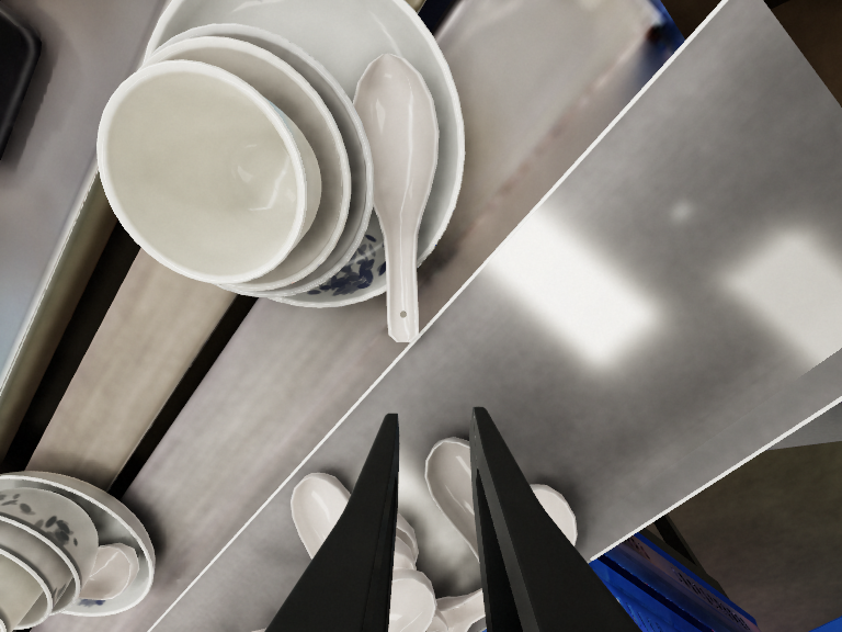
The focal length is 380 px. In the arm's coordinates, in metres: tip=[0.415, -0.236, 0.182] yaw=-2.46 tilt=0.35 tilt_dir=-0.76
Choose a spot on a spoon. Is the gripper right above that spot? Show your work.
Spoon: pixel (401, 111)
Spot straight below the gripper: (437, 286)
Offset right in the picture ≈ -0.018 m
Offset up in the picture ≈ 0.092 m
Picture right, in the arm's axes = (cos(yaw), sin(yaw)) = (cos(-2.46), sin(-2.46)) = (-0.777, -0.630)
Picture up, in the arm's axes = (-sin(yaw), cos(yaw)) = (0.630, -0.777)
Move = offset right · picture right + offset up · picture up = -0.018 · (-0.777, -0.630) + 0.092 · (0.630, -0.777) = (0.072, -0.060) m
New position = tip + move = (0.415, -0.236) + (0.072, -0.060) = (0.487, -0.296) m
Distance to move = √(0.072² + (-0.060)²) = 0.094 m
Lined up (within 0.02 m)? 0.094 ≥ 0.02, so no
